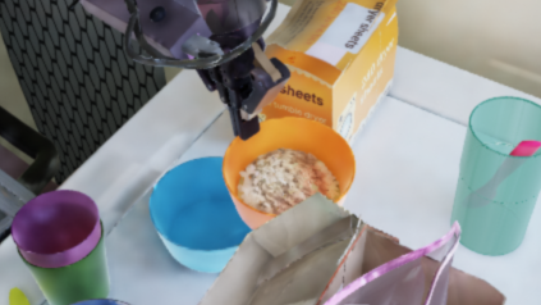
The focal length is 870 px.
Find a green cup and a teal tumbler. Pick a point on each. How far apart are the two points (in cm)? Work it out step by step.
Green cup: pixel (64, 286), depth ≈ 76.4 cm
Teal tumbler: pixel (505, 191), depth ≈ 77.0 cm
Difference across the image ≈ 39.7 cm
Depth difference = 77.0 - 76.4 = 0.6 cm
Total distance = sqrt(difference across the image^2 + depth difference^2) = sqrt(39.7^2 + 0.6^2) = 39.7 cm
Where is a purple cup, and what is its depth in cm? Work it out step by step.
Pixel: (37, 231)
Opposite edges: (13, 237), (99, 220)
Span in pixels = sqrt((99 - 13)^2 + (237 - 220)^2) = 88 px
True span ≈ 7.6 cm
Distance from the camera = focal length * true span / span in pixels = 870 * 7.6 / 88 = 75.1 cm
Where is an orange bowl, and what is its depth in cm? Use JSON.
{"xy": [310, 139], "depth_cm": 82.2}
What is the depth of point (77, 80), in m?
1.53
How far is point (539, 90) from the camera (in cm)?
107.4
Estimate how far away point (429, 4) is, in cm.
108.7
